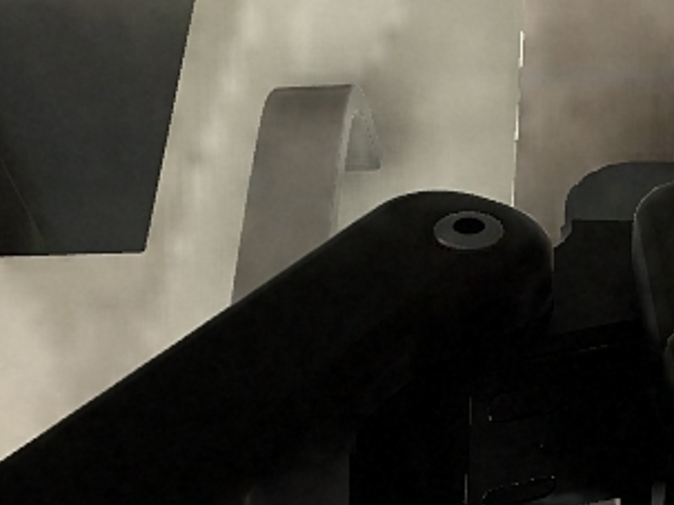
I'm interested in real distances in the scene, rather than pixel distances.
Point (216, 290) and point (330, 441) sit about seventeen centimetres from each other.
Point (1, 377) is at a depth of twenty-seven centimetres.
From point (1, 377) to point (203, 167) it is five centimetres.
Seen from the camera, point (203, 167) lies at a depth of twenty-nine centimetres.
Along the camera's viewing axis, point (301, 385) is eleven centimetres out.
Between point (428, 105) and point (330, 441), the more distant from the lens is point (428, 105).
Measured from the camera, point (216, 290) is twenty-seven centimetres away.
